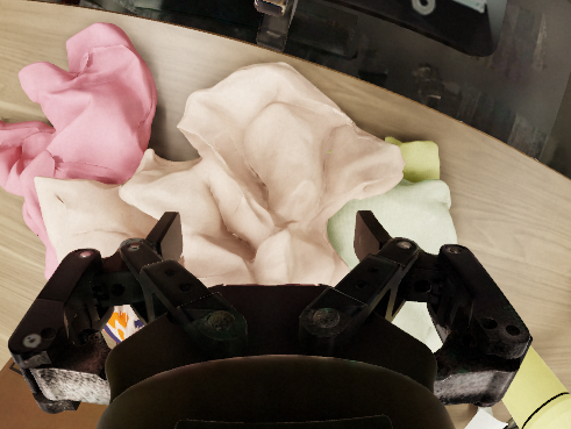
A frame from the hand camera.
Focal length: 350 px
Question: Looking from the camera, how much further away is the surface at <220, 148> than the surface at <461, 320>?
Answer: 15 cm

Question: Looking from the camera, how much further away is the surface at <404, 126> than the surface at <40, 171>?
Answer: 8 cm

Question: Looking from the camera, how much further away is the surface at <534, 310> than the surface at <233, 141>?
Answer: 13 cm

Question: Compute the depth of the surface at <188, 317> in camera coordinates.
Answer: 8 cm

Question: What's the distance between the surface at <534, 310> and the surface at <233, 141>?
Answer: 45 cm

